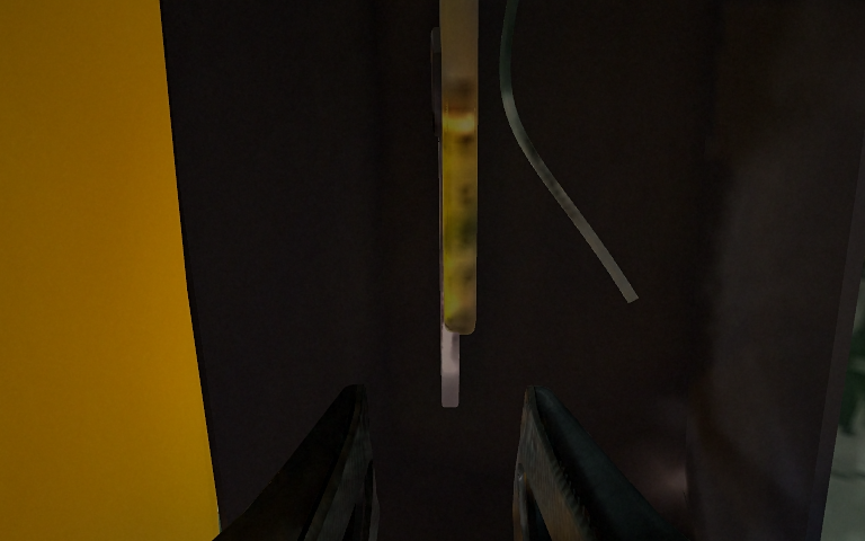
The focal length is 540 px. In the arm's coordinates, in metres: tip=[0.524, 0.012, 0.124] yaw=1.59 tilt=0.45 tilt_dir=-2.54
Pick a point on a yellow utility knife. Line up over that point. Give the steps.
Yellow utility knife: at (457, 298)
Where the gripper would land: (524, 261)
Offset right in the picture ~ -0.024 m
Offset up in the picture ~ -0.011 m
Picture right, in the arm's axes = (cos(yaw), sin(yaw)) = (cos(1.59), sin(1.59)) = (-0.019, 1.000)
Picture up, in the arm's axes = (-sin(yaw), cos(yaw)) = (-1.000, -0.019)
Move = offset right * picture right + offset up * picture up = -0.024 * (-0.019, 1.000) + (-0.011) * (-1.000, -0.019) = (0.011, -0.024) m
New position = tip + move = (0.524, 0.012) + (0.011, -0.024) = (0.535, -0.012) m
Length of the move = sqrt(0.011**2 + (-0.024)**2) = 0.026 m
Lined up already (within 0.02 m)? 0.026 >= 0.02, so no
